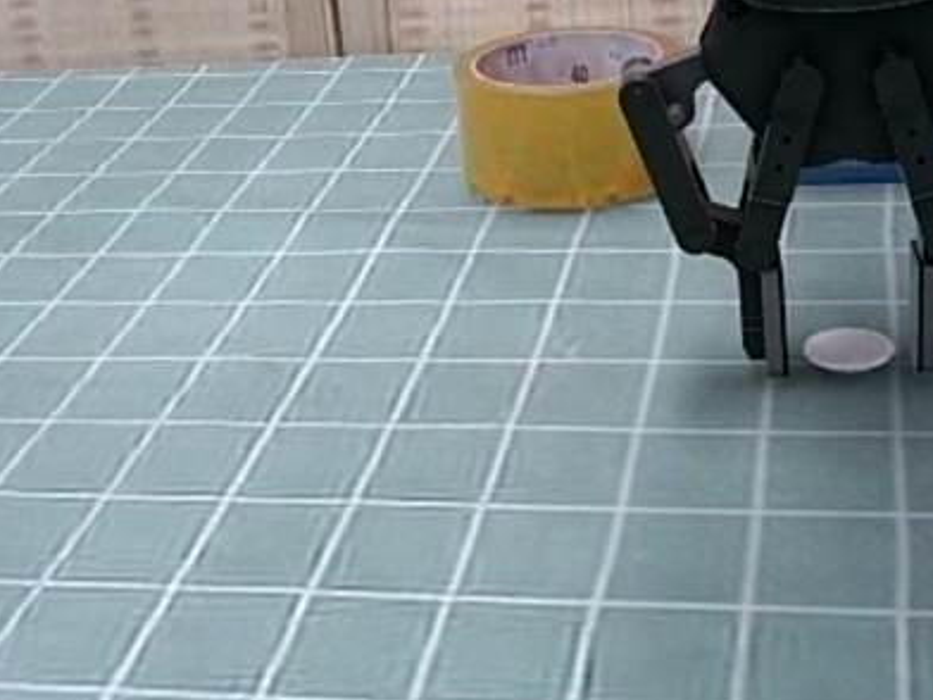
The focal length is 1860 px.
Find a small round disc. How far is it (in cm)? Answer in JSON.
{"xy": [850, 348], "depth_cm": 58.8}
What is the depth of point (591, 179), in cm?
73.5
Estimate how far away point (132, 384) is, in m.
0.630
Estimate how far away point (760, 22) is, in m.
0.540
